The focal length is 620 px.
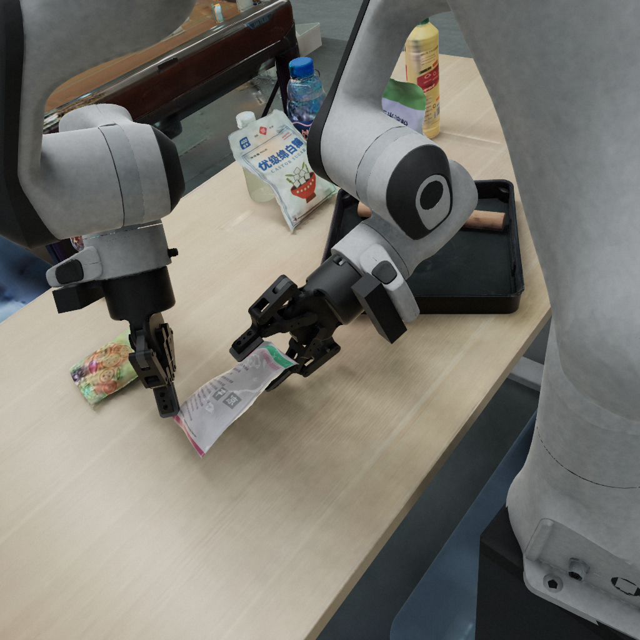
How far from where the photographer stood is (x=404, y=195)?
0.64m

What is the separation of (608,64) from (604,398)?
0.16 m

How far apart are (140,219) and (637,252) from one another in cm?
45.8

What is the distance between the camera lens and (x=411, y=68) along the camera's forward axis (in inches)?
43.53

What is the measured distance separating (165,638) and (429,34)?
3.205ft

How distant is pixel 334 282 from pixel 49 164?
0.32 m

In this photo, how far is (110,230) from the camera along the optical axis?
2.159 ft

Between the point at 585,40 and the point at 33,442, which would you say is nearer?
the point at 585,40

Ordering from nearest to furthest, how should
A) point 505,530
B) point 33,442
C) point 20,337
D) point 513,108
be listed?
point 513,108, point 505,530, point 33,442, point 20,337

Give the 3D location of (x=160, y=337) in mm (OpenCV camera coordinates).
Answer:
(-181, 20, 708)

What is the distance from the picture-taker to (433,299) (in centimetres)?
82.3

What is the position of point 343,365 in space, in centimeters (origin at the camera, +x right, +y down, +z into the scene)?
(3.0, 5.8, 80.6)

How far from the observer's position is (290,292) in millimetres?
688

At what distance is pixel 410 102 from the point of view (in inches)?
37.94

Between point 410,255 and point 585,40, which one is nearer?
point 585,40

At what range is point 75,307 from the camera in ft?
2.20

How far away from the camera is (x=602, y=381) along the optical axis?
0.30m

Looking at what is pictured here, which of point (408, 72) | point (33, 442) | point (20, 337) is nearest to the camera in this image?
point (33, 442)

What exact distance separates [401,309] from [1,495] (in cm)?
51.7

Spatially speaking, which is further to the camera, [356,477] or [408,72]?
[408,72]

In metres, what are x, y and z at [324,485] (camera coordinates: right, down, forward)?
(0.005, 0.181, 0.682)

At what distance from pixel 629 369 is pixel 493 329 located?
0.53m

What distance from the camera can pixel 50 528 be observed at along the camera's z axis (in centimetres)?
69.5
